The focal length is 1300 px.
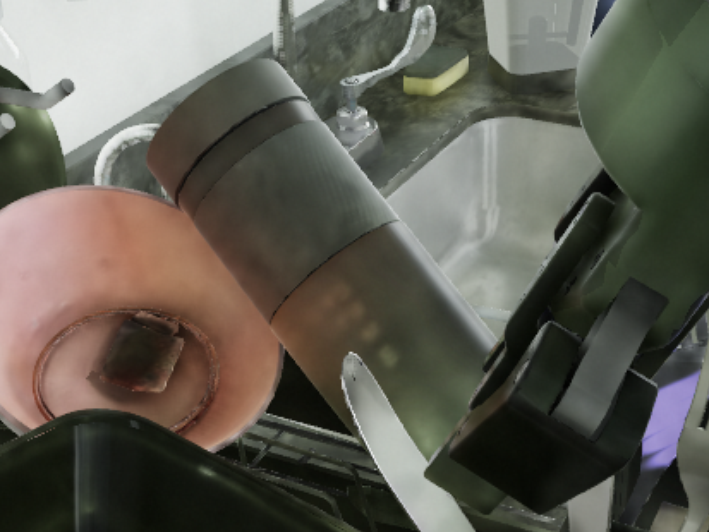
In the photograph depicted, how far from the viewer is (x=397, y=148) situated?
45.60 inches

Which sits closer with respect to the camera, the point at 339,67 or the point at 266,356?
the point at 266,356

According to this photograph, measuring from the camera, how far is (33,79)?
2.876 feet

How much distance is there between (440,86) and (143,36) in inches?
14.72

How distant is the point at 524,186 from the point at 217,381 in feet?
2.377

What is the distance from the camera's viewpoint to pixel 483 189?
1.272 metres

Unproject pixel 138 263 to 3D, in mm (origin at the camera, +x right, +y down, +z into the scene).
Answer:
(-106, -1, 634)

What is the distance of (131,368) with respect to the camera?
0.598m

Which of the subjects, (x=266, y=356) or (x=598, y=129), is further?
(x=266, y=356)

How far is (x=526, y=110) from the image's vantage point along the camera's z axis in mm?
1238

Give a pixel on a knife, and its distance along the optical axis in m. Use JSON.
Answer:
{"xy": [366, 409], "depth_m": 0.393}

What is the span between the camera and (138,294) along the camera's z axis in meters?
0.633

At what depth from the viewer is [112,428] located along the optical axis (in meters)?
0.520

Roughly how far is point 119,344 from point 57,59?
1.155 ft

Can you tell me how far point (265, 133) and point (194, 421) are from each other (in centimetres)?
13.3

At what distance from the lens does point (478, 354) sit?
0.543 m

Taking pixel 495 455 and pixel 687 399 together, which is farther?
pixel 687 399

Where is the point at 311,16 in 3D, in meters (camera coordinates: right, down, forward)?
(-0.039, -0.224, 1.171)
